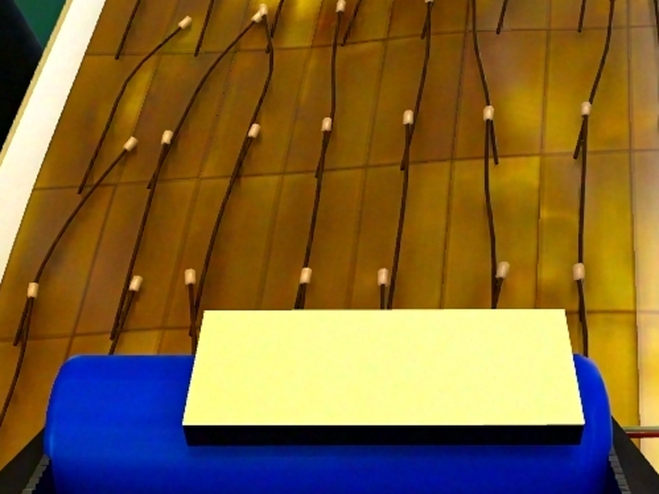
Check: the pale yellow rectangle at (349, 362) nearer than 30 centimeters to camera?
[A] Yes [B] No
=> A
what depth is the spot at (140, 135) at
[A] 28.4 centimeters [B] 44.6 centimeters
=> A
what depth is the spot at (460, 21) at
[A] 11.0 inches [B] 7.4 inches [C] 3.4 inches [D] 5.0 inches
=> A
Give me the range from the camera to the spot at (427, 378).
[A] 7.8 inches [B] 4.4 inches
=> B
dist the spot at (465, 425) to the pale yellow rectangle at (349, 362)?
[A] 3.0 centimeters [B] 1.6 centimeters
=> B
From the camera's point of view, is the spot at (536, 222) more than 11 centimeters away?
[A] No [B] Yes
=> B
